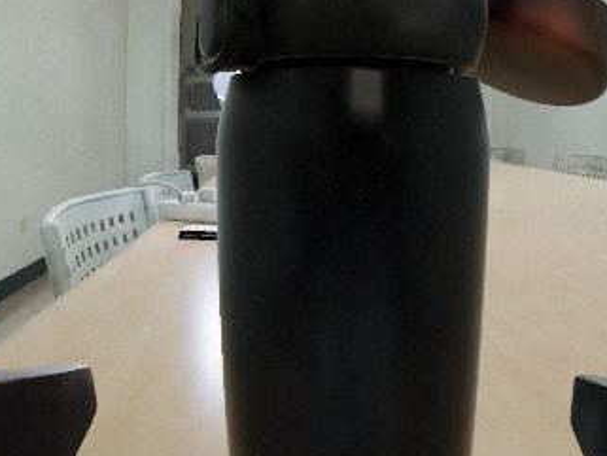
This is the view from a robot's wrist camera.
[request] closer to camera: the white power strip seen at (174, 212) or the surface at (513, 67)?
(1) the white power strip seen at (174, 212) (2) the surface at (513, 67)
[reply] 2
[request] closer to camera: the surface at (558, 2) or the surface at (69, 383)?
(1) the surface at (69, 383) (2) the surface at (558, 2)
[reply] 1
[request] closer to camera: the surface at (165, 279) or the black insulated cup seen at (350, 415)?
(1) the surface at (165, 279) (2) the black insulated cup seen at (350, 415)
[reply] 2
[request] Estimate how far from the lens the surface at (413, 140) is.
(1) 11.6cm (2) 5.8cm (3) 23.2cm
[reply] 1
[request] What's the distance to the surface at (466, 42) from the camera position?
(1) 23.4cm (2) 12.3cm
[reply] 2
[request] Check whether the distance from the camera to the surface at (280, 337) exceeds 7cm.
(1) No (2) Yes
[reply] 2
